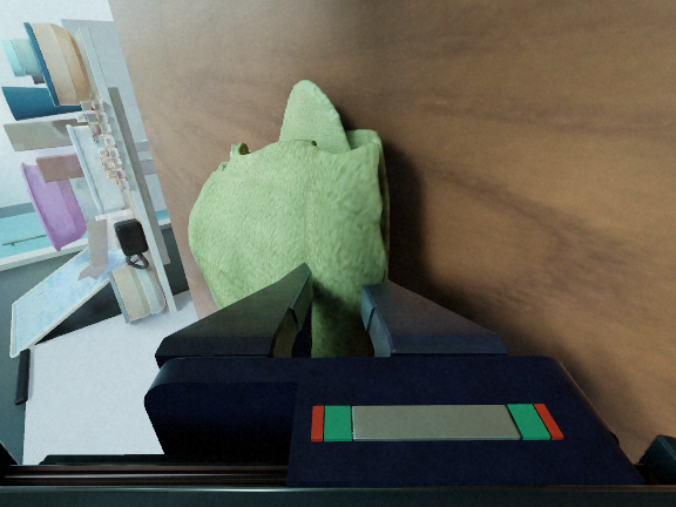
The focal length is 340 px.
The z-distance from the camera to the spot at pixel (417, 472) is 0.041 m.
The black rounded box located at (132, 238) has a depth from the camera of 0.927 m.
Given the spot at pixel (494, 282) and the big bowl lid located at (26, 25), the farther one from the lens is the big bowl lid located at (26, 25).
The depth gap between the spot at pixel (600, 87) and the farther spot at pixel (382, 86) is 0.051 m.
